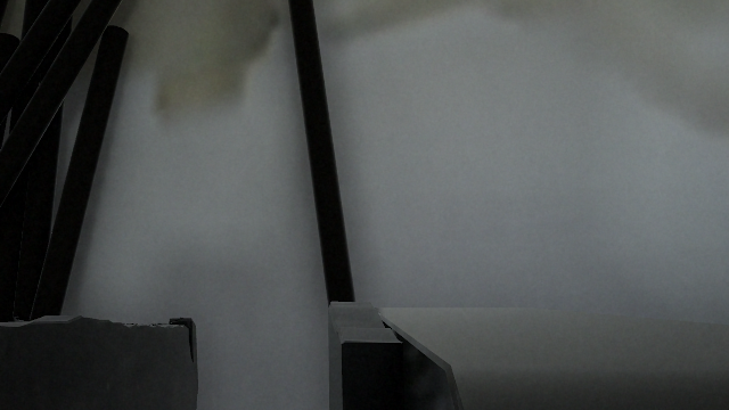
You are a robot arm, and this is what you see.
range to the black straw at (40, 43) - 0.134 metres
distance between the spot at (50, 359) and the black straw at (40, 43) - 0.094 metres
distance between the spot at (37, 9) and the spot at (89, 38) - 0.014 metres
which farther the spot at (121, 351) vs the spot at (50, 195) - The spot at (50, 195)
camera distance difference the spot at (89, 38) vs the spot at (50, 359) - 0.081 metres
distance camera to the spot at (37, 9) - 0.140 metres
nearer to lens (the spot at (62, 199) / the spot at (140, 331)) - The spot at (140, 331)
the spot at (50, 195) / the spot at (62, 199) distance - 0.004 metres
